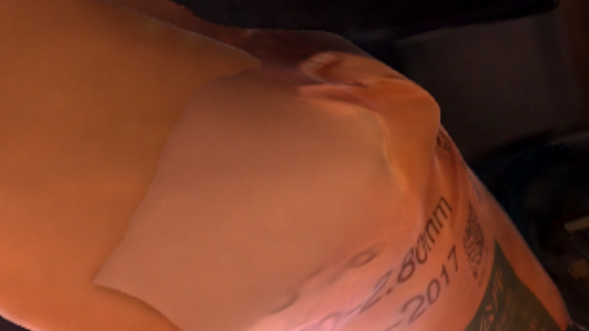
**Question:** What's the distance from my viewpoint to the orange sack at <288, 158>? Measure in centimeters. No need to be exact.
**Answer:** 72

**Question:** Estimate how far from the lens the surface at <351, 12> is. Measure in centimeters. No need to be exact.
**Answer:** 109

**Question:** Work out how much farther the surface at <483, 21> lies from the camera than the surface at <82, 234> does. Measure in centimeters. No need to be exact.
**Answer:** 32

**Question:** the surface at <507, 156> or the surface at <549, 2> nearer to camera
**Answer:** surface at <549, 2>

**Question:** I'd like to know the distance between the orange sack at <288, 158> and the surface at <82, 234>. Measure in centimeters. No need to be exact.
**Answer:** 17

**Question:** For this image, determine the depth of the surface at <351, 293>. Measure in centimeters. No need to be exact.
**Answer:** 73

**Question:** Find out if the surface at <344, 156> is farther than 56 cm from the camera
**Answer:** yes

